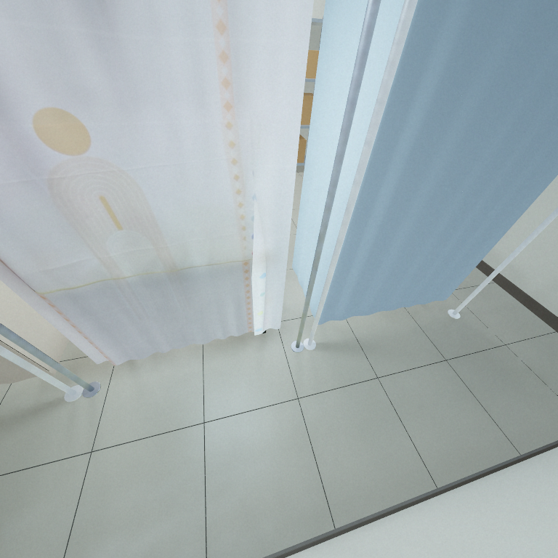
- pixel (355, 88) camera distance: 59 cm.
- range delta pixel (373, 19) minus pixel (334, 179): -25 cm.
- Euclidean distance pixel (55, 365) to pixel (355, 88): 162 cm.
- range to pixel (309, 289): 114 cm.
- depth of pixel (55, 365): 107 cm.
